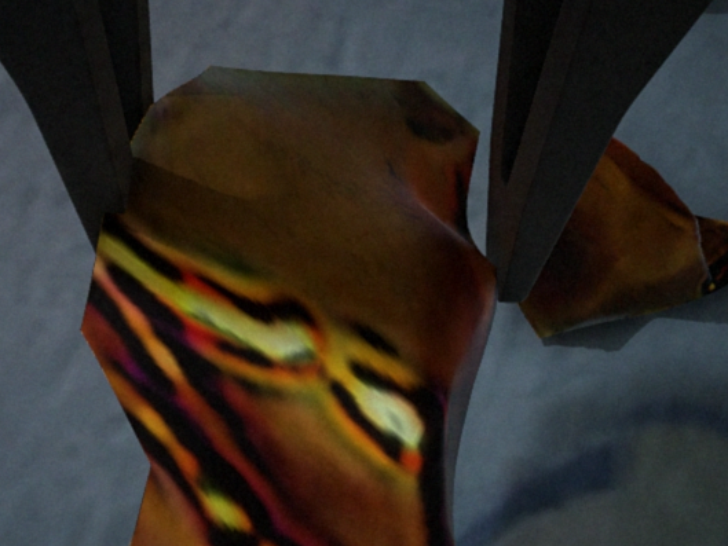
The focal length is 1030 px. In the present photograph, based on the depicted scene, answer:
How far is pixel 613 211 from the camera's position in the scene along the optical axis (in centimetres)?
20.9

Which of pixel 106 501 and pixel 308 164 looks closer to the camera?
pixel 308 164

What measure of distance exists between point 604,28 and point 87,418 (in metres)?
0.137

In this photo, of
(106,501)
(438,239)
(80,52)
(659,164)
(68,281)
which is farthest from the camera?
(659,164)

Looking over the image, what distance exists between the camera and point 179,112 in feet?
0.434

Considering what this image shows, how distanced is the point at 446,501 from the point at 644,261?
4.73 inches

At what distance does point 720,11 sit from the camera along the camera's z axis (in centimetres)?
26.2

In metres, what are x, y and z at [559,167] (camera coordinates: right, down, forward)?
(0.022, -0.012, 0.118)

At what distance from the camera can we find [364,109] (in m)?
0.150

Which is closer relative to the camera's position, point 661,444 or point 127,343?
point 127,343

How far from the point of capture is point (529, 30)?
13.6 centimetres

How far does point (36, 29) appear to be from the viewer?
0.327 feet

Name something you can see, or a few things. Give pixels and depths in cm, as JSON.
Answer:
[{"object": "crumpled orange-brown paper", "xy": [303, 248], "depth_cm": 12.0}]

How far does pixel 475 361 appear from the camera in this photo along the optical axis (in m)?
0.118

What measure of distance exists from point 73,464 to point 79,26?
11.9 cm

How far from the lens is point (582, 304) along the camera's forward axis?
8.26 inches

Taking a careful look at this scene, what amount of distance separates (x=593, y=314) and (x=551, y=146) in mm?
101

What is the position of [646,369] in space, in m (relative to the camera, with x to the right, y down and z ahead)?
(0.058, 0.020, 0.215)
